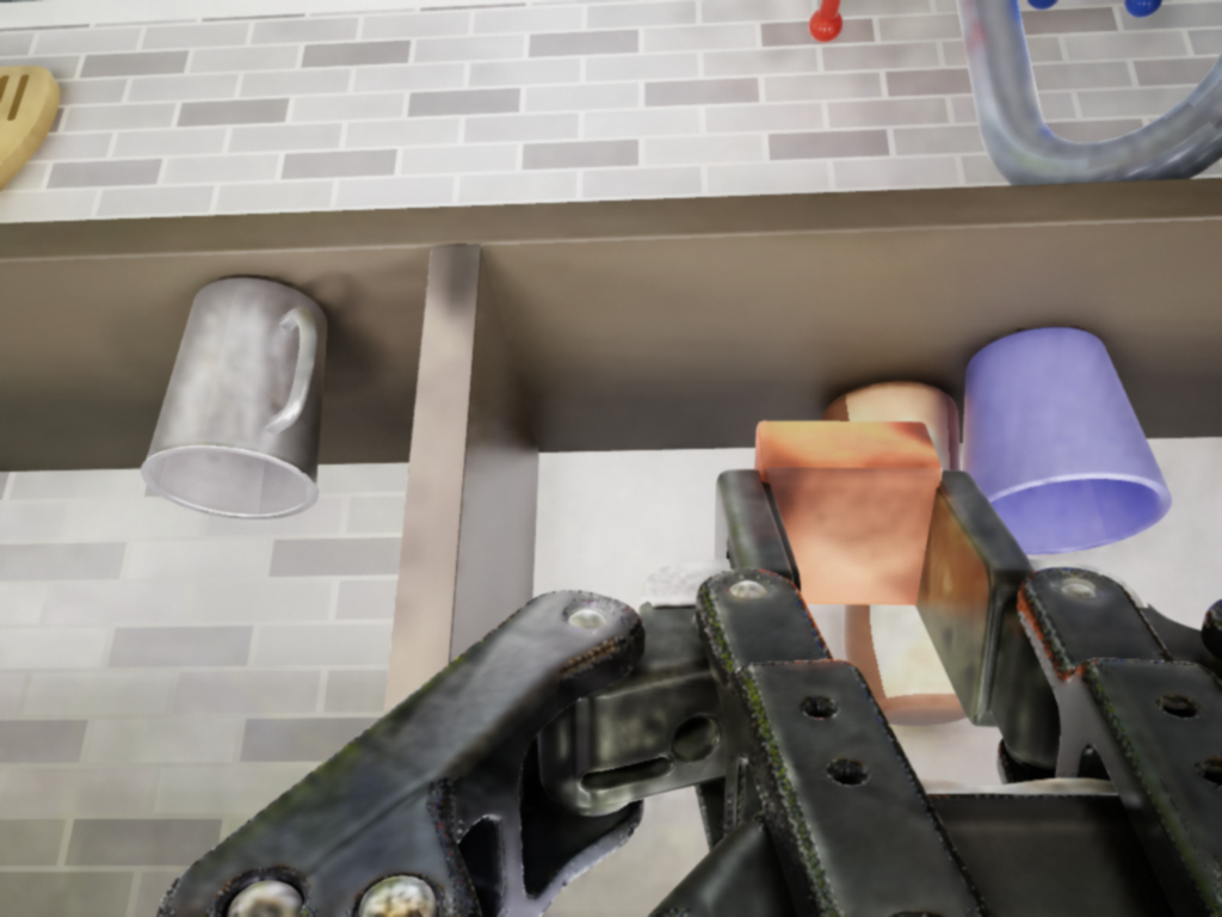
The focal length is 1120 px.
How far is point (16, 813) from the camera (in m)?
0.318
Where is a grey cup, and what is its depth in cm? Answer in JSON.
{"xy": [226, 406], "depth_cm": 24.9}
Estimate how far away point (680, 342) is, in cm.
29.4
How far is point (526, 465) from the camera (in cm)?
32.3
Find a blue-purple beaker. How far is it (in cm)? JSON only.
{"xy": [1068, 411], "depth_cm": 26.8}
